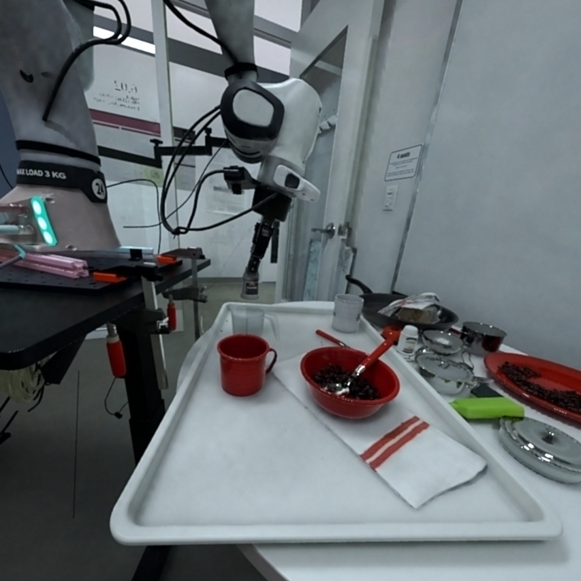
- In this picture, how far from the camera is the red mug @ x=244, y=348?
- The camera is 18.3 inches from the red mug @ x=244, y=348.
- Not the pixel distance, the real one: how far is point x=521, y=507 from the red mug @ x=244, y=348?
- Around 16.7 inches.
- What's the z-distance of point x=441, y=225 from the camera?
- Roughly 41.9 inches.
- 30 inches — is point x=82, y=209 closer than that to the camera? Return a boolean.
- True
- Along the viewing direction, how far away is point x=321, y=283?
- Somewhere near 65.0 inches.
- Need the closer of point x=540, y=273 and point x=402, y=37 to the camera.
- Point x=540, y=273 is the nearer one.
